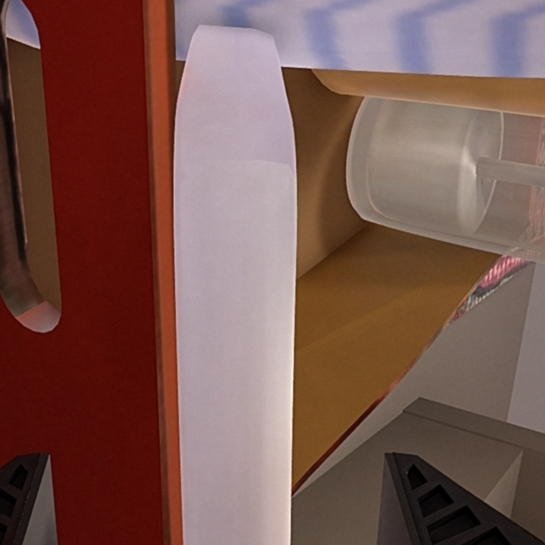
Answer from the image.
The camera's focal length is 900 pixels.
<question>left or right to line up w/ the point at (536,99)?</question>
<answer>right</answer>
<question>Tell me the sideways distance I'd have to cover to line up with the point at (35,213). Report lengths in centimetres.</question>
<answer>4.7 centimetres left</answer>
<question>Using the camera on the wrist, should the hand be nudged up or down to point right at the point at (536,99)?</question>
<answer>up</answer>
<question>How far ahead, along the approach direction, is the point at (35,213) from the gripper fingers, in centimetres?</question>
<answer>around 11.5 centimetres</answer>
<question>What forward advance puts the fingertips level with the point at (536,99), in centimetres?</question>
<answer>around 20.1 centimetres</answer>
